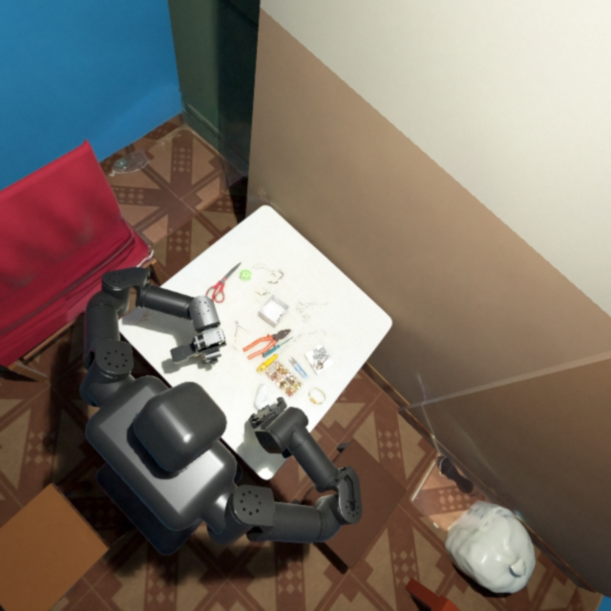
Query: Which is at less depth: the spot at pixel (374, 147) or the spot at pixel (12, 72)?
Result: The nearer one is the spot at pixel (374, 147).
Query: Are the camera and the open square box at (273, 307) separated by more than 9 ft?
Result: No
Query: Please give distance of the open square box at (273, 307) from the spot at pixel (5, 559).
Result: About 4.2 ft.
